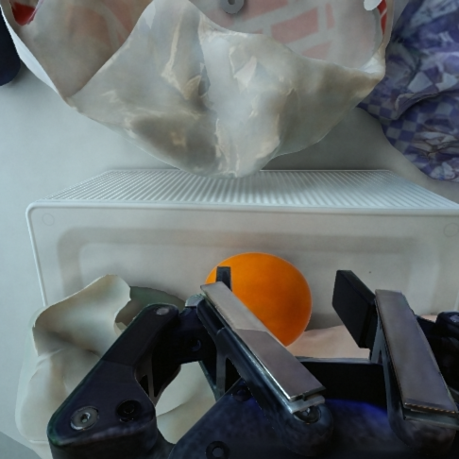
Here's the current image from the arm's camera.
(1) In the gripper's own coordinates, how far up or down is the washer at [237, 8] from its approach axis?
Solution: 20.6 cm up
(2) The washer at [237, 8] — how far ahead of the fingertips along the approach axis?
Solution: 23.3 cm
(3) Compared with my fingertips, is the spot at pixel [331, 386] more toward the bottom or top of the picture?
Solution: Bottom
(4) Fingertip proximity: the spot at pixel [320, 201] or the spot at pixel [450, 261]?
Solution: The spot at pixel [320, 201]
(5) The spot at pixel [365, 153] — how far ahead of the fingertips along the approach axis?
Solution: 22.8 cm
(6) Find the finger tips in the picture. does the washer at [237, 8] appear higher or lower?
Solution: Higher
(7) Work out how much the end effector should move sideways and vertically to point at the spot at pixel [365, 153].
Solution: 13.2 cm right and 5.9 cm up
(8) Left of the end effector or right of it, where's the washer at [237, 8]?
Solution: Left
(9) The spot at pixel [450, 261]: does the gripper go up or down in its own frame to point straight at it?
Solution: Down
